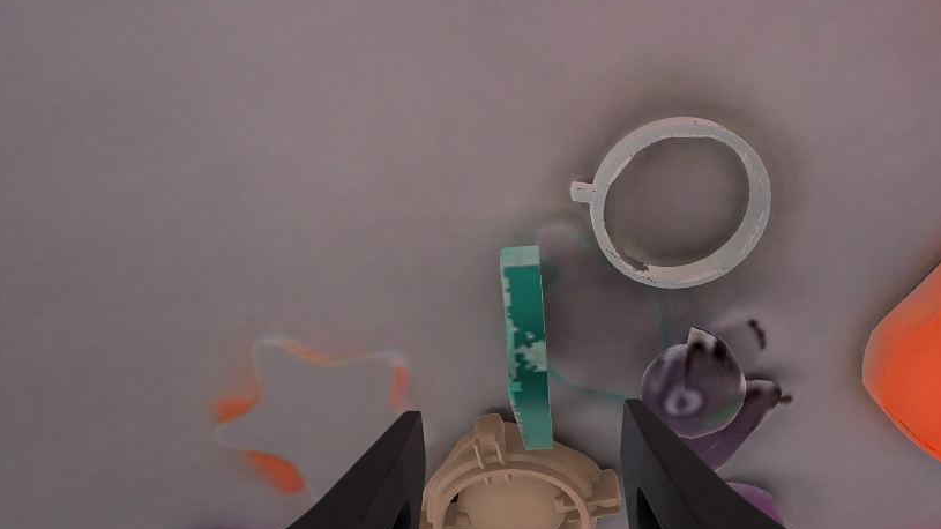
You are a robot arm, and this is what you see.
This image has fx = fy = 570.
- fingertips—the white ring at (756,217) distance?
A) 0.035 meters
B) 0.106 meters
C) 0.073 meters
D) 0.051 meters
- C) 0.073 meters
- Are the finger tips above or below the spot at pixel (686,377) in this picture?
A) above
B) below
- B) below
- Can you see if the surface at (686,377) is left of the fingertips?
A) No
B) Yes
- A) No
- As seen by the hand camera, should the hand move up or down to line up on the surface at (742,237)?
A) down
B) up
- B) up
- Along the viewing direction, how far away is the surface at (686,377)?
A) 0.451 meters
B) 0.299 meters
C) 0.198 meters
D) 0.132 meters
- D) 0.132 meters
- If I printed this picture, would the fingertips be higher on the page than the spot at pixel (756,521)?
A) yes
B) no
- A) yes
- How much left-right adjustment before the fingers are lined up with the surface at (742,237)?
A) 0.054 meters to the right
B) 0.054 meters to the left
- A) 0.054 meters to the right
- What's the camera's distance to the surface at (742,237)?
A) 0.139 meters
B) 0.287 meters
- A) 0.139 meters
